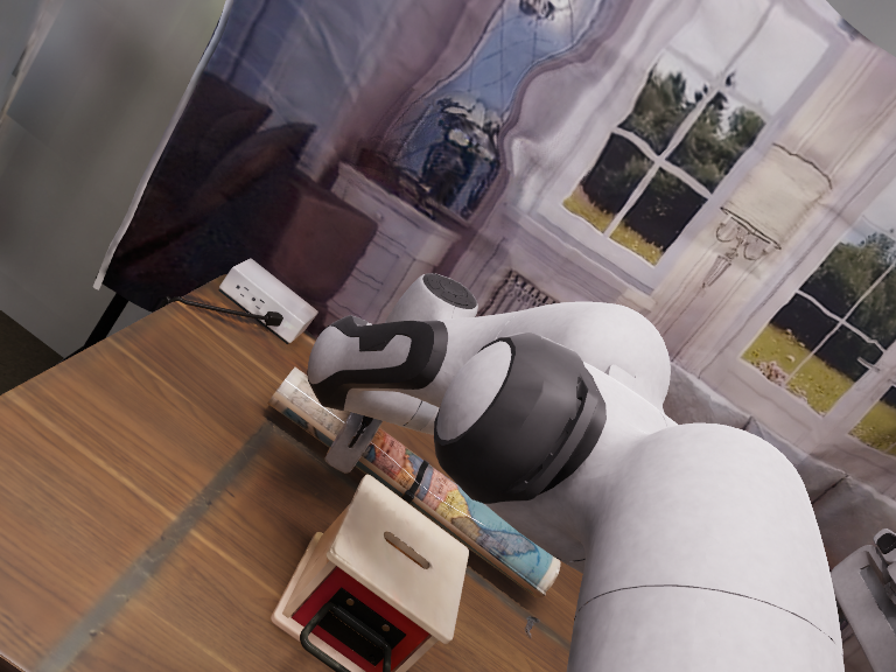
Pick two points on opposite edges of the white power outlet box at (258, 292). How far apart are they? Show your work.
True size ≈ 14.7 cm
Edge pixels: (230, 270), (305, 329)
Size in pixels = √((305 - 230)² + (329 - 270)²) = 95 px
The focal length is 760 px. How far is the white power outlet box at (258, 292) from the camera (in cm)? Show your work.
Distance from the camera = focal length × true size / size in pixels = 760 × 14.7 / 95 = 117.6 cm
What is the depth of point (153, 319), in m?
1.02
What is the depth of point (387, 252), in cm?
119.2
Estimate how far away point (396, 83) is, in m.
1.10
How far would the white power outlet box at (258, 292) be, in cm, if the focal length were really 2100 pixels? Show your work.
Distance from the camera = focal length × true size / size in pixels = 2100 × 14.7 / 95 = 324.9 cm
